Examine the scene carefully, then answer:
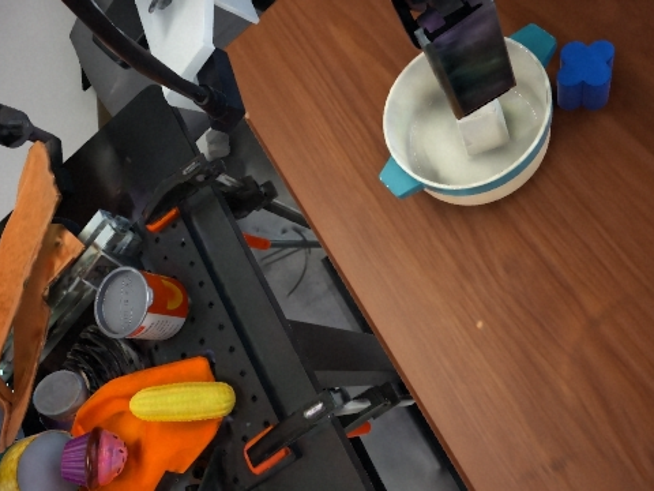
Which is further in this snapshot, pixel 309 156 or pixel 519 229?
pixel 309 156

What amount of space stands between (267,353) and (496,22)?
362mm

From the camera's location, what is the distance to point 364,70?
1.685 feet

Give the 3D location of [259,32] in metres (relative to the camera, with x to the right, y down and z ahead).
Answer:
(-0.074, -0.233, 0.581)

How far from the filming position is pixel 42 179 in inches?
22.94

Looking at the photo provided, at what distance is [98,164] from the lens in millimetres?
650

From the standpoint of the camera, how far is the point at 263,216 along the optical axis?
143.2 cm

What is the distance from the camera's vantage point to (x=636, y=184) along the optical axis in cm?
39.1

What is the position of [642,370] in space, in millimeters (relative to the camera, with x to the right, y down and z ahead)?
(218, 86, 365)

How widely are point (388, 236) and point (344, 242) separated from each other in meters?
0.043

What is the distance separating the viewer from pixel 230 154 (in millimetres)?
1526

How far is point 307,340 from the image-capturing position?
721 millimetres

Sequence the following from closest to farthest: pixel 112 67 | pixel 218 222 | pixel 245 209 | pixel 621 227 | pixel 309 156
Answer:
pixel 621 227
pixel 309 156
pixel 218 222
pixel 245 209
pixel 112 67

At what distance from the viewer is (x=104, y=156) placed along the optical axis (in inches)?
25.54

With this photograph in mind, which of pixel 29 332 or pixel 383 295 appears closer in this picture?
pixel 383 295

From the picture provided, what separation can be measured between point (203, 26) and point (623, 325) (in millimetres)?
348

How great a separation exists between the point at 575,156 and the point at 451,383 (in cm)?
20.3
